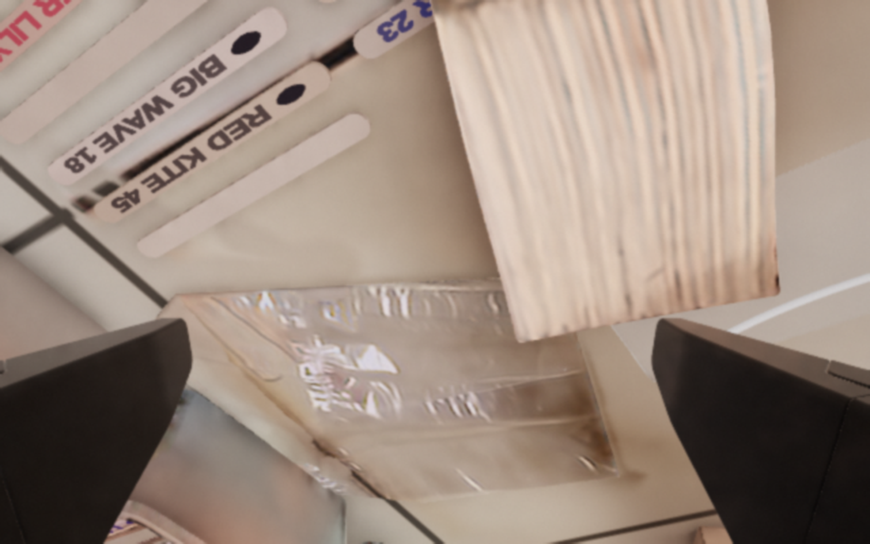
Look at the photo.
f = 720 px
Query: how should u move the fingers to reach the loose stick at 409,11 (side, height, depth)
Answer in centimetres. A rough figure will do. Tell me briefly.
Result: You'd move 0 cm left, 5 cm up and 11 cm forward.
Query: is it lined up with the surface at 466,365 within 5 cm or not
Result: no
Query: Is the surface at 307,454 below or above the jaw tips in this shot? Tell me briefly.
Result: The surface at 307,454 appears below the jaw tips in the shot.
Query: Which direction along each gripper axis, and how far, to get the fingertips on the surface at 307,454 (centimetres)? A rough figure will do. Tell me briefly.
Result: The move is 6 cm left, 18 cm down and 18 cm forward.
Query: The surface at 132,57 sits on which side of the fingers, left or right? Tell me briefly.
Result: Left.
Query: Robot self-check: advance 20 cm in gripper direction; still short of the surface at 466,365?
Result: no
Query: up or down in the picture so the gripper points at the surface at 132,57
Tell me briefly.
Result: It has to go up to point at the surface at 132,57.
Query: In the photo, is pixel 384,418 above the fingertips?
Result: No.
